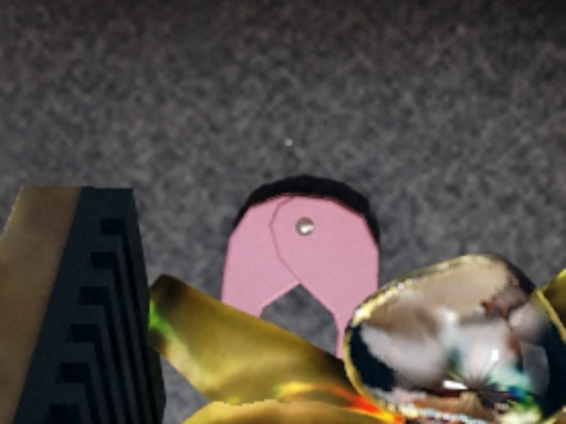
The surface at (530, 70) appears at a camera distance of 20.5 centimetres.
From the look of it, the surface at (183, 271) is 21.2 centimetres from the camera.
The range from the camera to the surface at (542, 242) is 20.8 centimetres.
Relative to the camera, the surface at (284, 91) sits at a depth of 20.8 centimetres.
The surface at (175, 23) is at a depth of 20.8 centimetres.
The surface at (402, 39) lies at roughly 20.6 centimetres from the camera.
From the surface at (175, 23) to the surface at (284, 91) it is 1.8 centimetres.
